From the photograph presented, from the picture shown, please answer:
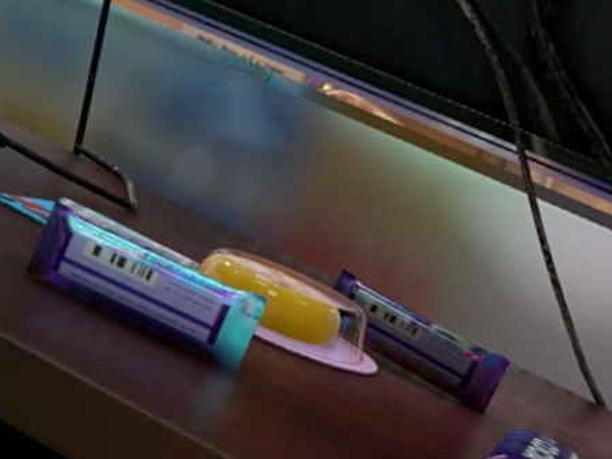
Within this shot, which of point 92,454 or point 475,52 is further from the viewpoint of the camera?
point 475,52

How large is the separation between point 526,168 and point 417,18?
101 mm

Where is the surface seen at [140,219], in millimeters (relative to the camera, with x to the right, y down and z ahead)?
(-75, -5, 665)

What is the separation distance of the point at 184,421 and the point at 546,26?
424mm

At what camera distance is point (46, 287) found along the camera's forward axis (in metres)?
0.438

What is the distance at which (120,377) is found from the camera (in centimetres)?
37.3

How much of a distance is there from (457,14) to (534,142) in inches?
3.22

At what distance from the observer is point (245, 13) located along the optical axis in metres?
0.780

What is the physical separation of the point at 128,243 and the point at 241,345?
0.150 ft

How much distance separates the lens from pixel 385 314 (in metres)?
0.562

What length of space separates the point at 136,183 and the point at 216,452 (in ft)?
1.498

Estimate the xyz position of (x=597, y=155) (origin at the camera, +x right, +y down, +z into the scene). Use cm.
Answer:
(14.0, -3.6, 70.8)

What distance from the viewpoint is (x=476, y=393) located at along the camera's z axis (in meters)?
0.550

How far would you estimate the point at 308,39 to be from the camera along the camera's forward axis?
0.770 metres

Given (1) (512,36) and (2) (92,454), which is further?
(1) (512,36)

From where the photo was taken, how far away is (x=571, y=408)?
0.664 metres

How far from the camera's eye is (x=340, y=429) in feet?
1.391

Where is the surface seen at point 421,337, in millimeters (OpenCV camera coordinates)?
(44, 41, 556)

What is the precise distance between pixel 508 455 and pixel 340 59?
0.362 meters

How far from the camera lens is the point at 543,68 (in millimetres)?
736
